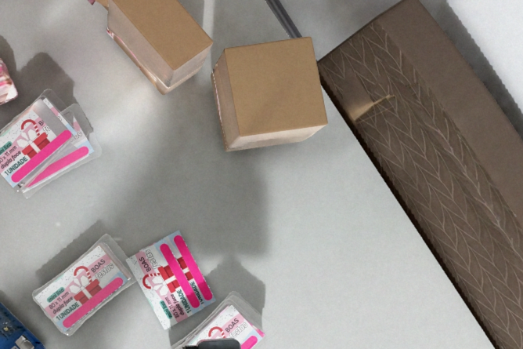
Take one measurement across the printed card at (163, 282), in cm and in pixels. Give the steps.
Real size ≈ 9.0 cm
Endpoints: (144, 248), (184, 319)
Size in the image = sqrt((184 - 144)^2 + (319 - 248)^2) = 81 px
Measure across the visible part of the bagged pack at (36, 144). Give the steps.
Real size ≈ 6.1 cm
Endpoints: (13, 118), (52, 162)
Size in the image = sqrt((52 - 13)^2 + (162 - 118)^2) = 59 px
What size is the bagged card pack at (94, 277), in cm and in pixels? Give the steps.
Real size ≈ 10.9 cm
Endpoints: (47, 317), (125, 253)
Size in the image = sqrt((125 - 47)^2 + (317 - 253)^2) = 101 px
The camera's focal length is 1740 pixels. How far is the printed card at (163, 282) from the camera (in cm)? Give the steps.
Distance = focal length * real size / size in the image = 1740 * 9.0 / 81 = 193.3 cm
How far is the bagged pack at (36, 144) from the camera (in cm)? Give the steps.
Distance = focal length * real size / size in the image = 1740 * 6.1 / 59 = 179.9 cm
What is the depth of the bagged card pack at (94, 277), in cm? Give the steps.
Distance = focal length * real size / size in the image = 1740 * 10.9 / 101 = 187.8 cm
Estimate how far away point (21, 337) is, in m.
1.91
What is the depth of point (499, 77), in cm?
184.5
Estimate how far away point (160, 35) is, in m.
1.70
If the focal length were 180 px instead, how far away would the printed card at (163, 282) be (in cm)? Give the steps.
Distance = focal length * real size / size in the image = 180 * 9.0 / 81 = 20.0 cm
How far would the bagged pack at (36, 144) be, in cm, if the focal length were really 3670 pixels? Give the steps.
Distance = focal length * real size / size in the image = 3670 * 6.1 / 59 = 379.4 cm
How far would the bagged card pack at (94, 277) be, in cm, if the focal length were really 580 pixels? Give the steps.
Distance = focal length * real size / size in the image = 580 * 10.9 / 101 = 62.6 cm
